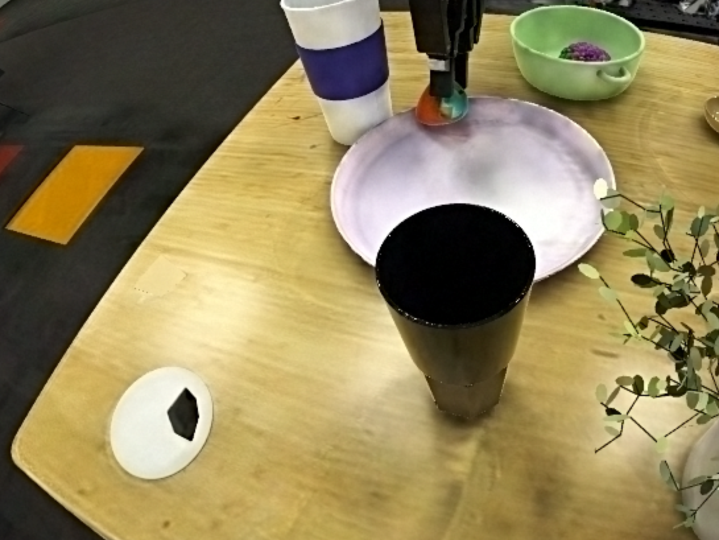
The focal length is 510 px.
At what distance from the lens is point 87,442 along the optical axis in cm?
35.2

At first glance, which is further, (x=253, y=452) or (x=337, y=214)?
(x=337, y=214)

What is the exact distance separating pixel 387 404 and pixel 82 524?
1.278 metres

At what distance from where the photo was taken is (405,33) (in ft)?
2.153

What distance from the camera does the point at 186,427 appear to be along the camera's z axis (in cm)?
34.5

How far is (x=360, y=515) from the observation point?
283mm

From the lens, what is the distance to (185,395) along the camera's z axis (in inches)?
14.27

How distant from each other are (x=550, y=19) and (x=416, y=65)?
181mm

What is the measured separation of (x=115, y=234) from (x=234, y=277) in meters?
1.673

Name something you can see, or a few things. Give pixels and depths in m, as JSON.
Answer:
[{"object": "toy strawberry", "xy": [442, 108], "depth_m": 0.450}, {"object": "black cup", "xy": [468, 291], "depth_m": 0.289}, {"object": "white cup", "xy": [355, 27], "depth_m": 0.400}]

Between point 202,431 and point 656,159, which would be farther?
point 656,159

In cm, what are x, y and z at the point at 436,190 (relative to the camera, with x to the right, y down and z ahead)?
(6.7, -7.0, 43.8)

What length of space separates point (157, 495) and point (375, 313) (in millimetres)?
209

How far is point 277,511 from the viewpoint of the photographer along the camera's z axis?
0.294m

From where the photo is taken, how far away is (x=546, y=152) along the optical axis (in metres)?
0.442

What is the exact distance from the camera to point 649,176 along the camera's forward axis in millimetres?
402

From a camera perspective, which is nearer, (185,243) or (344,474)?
(344,474)

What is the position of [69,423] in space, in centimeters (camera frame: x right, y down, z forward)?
(-24.7, 12.8, 36.7)
